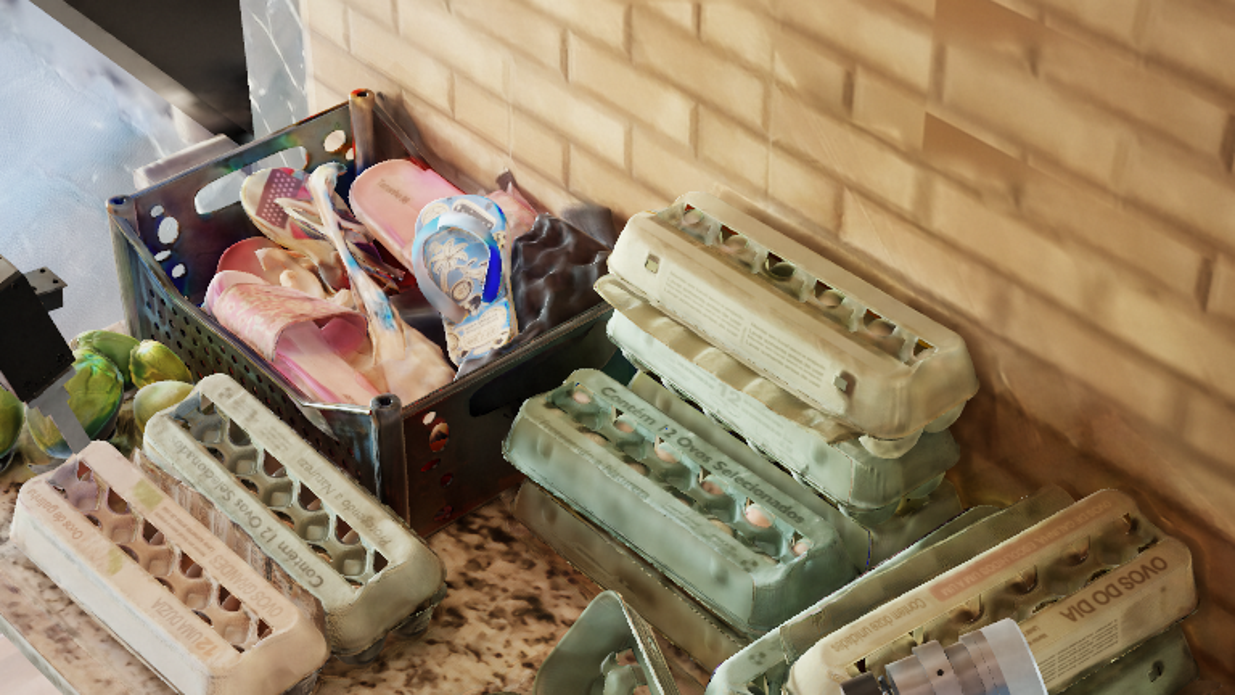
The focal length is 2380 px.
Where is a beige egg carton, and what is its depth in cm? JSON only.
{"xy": [225, 554], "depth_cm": 179.9}
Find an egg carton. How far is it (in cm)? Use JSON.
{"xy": [777, 571], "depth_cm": 170.2}
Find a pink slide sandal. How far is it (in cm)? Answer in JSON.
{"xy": [322, 378], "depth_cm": 196.3}
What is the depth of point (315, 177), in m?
2.155
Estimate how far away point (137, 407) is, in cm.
199.7
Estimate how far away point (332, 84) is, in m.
2.272
